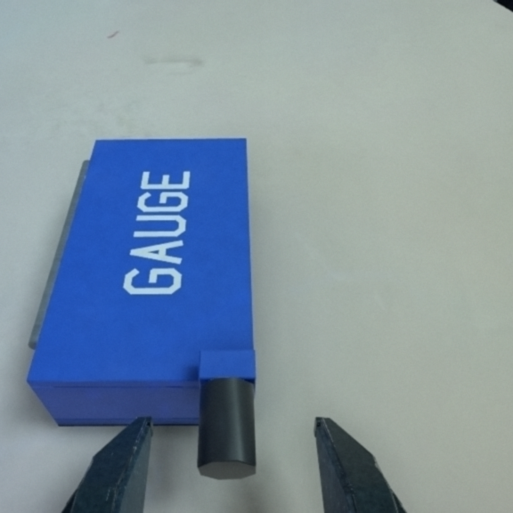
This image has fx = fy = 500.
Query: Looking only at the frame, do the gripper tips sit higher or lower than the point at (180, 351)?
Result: lower
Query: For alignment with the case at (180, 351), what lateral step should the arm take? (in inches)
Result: left: 0.6 inches
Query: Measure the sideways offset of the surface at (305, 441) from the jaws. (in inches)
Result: right: 0.9 inches
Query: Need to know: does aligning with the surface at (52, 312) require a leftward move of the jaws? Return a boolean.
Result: true
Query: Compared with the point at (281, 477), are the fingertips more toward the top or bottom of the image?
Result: top
